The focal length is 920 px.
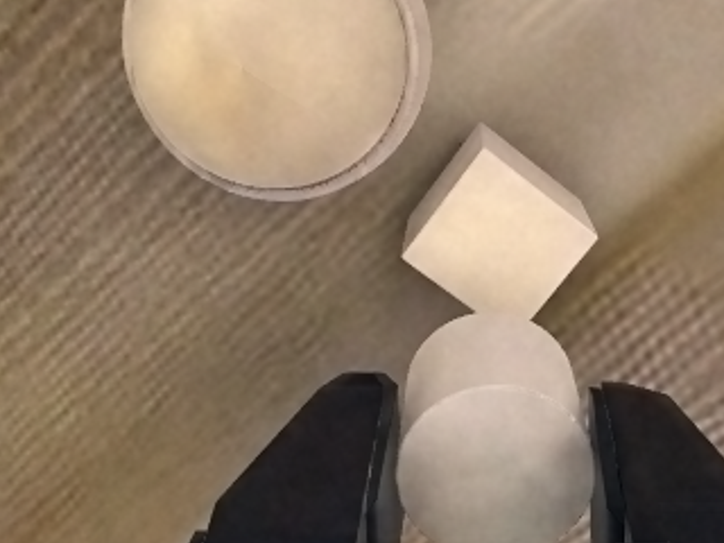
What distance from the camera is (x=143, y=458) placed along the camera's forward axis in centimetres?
24.4

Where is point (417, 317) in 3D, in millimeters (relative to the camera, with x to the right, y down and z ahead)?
(14, 11, 225)

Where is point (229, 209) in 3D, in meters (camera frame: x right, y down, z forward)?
(-0.030, -0.014, 0.221)

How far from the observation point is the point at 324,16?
5.24 inches

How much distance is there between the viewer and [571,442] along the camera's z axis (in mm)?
125

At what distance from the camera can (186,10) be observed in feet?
0.44

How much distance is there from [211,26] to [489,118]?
0.09 metres

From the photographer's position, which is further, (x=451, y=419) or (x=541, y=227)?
(x=541, y=227)

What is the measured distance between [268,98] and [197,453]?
0.437 ft

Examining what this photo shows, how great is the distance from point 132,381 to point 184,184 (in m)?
0.05

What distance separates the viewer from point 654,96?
0.664ft

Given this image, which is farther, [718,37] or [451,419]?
[718,37]

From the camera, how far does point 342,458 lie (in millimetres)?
115

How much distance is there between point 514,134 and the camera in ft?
0.68

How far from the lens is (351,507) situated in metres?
0.10

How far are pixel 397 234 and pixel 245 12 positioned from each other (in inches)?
3.72

